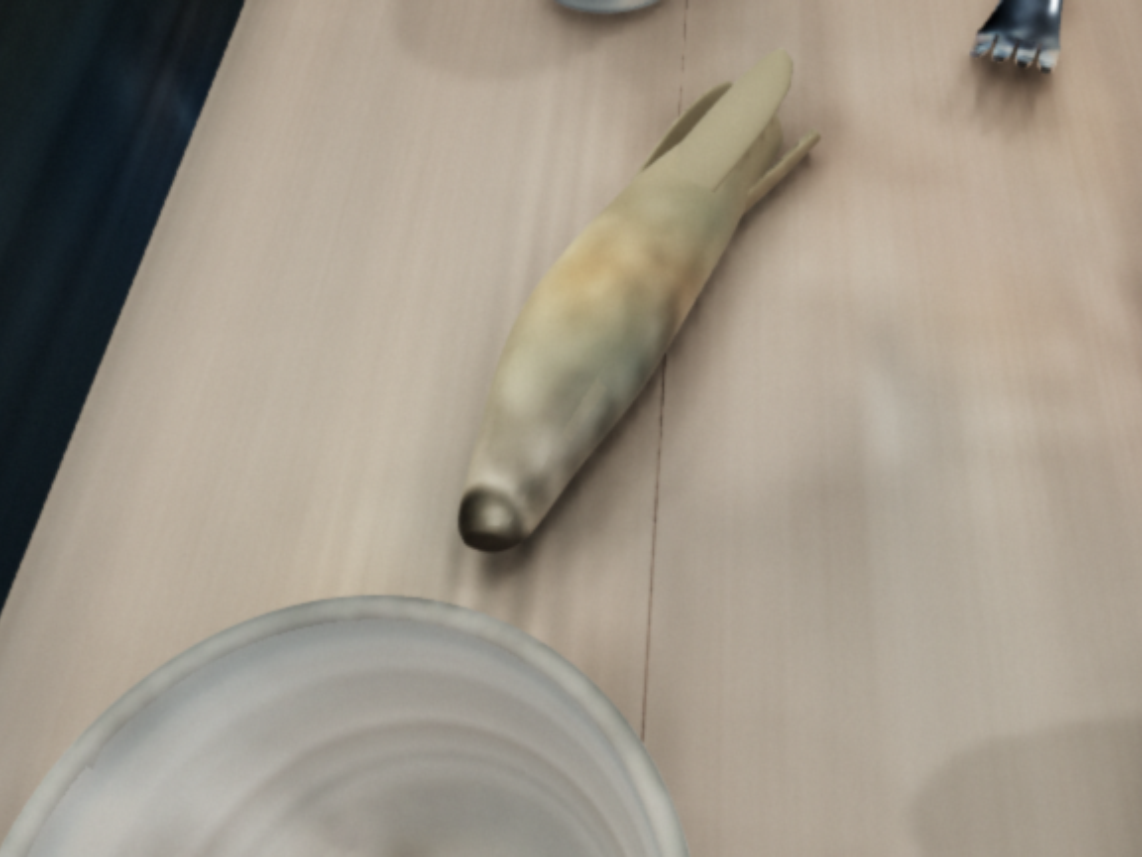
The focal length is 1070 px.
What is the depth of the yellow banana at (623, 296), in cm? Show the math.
Physical span ≈ 3.3 cm
Endpoints: (563, 253), (675, 333)
Span in the image = √((675 - 563)² + (333 - 253)²) = 138 px
Distance = focal length × physical span / span in the image = 1070 × 3.3 / 138 = 25.6 cm
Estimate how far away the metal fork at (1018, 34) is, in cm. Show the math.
Physical span ≈ 2.5 cm
Endpoints: (977, 33), (1060, 37)
Span in the image = √((1060 - 977)² + (37 - 33)²) = 83 px
Distance = focal length × physical span / span in the image = 1070 × 2.5 / 83 = 32.2 cm
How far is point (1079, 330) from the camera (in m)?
0.27
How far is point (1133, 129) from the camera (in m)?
0.30
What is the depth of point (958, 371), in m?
0.26
